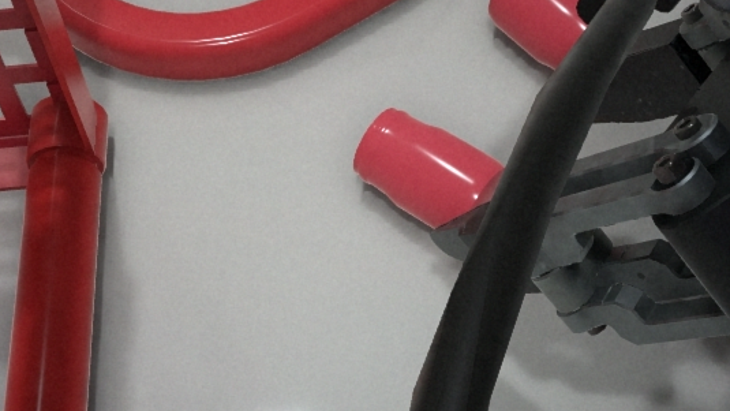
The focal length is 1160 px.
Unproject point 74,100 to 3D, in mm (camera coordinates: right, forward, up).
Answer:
(-85, 336, 31)

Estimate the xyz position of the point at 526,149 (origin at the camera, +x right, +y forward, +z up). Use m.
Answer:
(0.014, 0.101, 0.005)

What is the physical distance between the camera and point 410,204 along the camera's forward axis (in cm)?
34.8

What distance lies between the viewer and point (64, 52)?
328 mm

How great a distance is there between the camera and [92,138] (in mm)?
357

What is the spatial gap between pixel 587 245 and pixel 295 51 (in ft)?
0.59

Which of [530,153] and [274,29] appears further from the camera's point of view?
[274,29]

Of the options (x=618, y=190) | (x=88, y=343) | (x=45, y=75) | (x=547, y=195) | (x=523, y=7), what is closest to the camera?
(x=547, y=195)

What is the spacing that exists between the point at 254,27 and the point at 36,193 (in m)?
0.09

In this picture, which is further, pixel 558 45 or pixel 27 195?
pixel 558 45

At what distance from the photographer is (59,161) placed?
0.35 metres

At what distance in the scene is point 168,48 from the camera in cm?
37.9

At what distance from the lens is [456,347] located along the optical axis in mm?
85

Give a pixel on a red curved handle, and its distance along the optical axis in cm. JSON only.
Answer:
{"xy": [131, 40], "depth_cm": 38.1}

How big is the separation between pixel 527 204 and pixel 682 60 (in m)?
0.20

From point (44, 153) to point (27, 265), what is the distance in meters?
0.04

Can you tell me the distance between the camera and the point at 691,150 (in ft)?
0.70

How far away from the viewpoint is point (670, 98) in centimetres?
29.9
